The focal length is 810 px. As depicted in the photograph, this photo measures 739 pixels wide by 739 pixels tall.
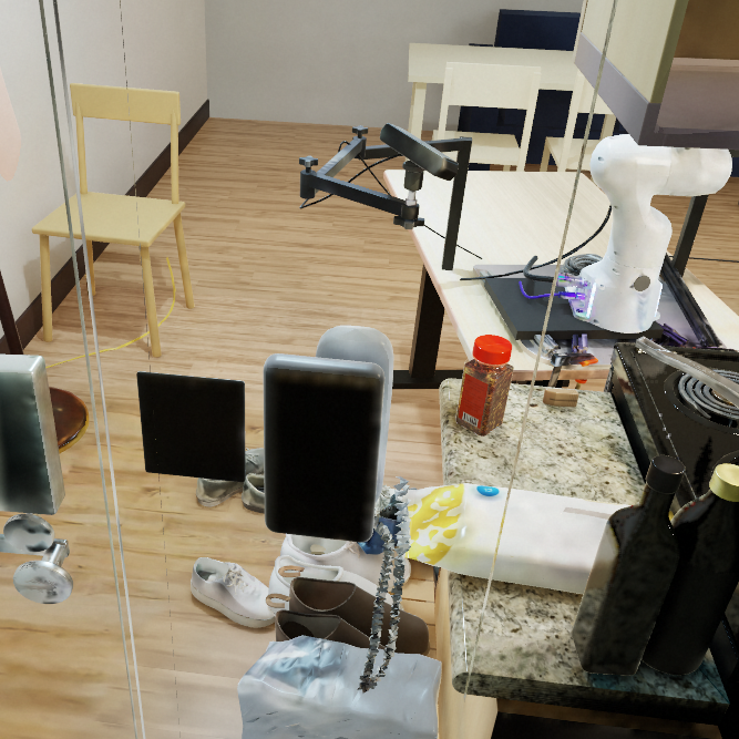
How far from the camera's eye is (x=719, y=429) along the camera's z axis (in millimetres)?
1231

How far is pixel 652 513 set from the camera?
0.807m

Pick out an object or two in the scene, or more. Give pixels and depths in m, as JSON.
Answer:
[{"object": "blue-grey package", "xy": [316, 681], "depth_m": 1.143}, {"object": "dark bottle", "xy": [625, 594], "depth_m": 0.841}, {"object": "running shoe", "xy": [231, 583], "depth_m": 1.964}]

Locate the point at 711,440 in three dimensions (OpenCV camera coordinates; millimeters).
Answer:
(487, 101, 1209)

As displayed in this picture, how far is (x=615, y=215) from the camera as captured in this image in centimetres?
165.3

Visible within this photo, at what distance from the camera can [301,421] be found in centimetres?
69.8

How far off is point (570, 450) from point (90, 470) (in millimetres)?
1640

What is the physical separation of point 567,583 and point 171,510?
1540 mm

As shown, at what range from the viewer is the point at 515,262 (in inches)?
82.59

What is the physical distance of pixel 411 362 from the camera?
2.810 meters

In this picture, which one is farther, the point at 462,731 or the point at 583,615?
the point at 462,731

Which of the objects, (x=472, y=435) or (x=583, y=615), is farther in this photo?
(x=472, y=435)

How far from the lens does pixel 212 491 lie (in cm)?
228.9

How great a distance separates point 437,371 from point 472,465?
1.675m

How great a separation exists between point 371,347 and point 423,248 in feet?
4.775

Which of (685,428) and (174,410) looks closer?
(174,410)

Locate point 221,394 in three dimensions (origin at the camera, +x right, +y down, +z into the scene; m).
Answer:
(-0.130, 0.022, 0.693)

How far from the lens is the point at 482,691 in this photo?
912mm
